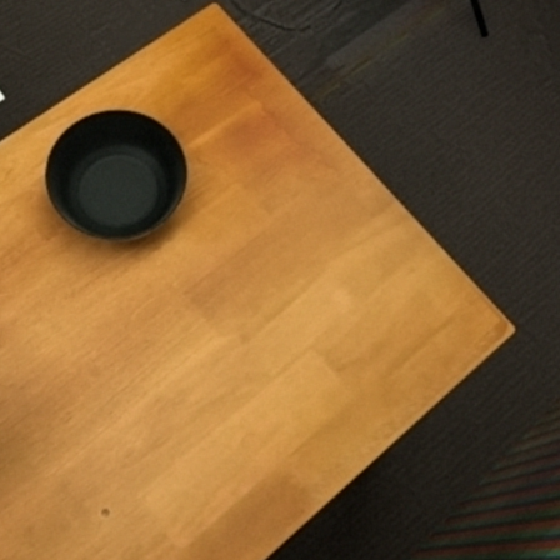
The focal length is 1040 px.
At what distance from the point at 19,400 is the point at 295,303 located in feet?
1.117

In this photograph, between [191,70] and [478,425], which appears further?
[478,425]

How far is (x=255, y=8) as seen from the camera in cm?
224.4

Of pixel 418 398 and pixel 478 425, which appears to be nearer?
pixel 418 398

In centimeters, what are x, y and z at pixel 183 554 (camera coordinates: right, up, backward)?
(-10.6, -29.4, -117.5)

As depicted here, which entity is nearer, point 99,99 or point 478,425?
point 99,99

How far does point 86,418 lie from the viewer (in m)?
1.207

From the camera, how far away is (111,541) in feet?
3.843

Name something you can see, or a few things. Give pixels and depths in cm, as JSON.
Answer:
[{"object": "black bowl", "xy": [125, 193], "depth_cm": 129.0}]

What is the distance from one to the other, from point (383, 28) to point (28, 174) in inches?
47.06

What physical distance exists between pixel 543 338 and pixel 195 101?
103.0cm

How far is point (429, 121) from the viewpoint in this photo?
220.2cm

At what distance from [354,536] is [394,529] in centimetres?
7.4

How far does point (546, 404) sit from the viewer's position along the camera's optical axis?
2042 mm

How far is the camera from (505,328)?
4.239 ft

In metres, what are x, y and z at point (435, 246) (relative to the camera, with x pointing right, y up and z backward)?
(0.196, 0.043, -1.315)

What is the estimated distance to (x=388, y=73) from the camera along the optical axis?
2.228 metres

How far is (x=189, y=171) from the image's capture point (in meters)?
1.311
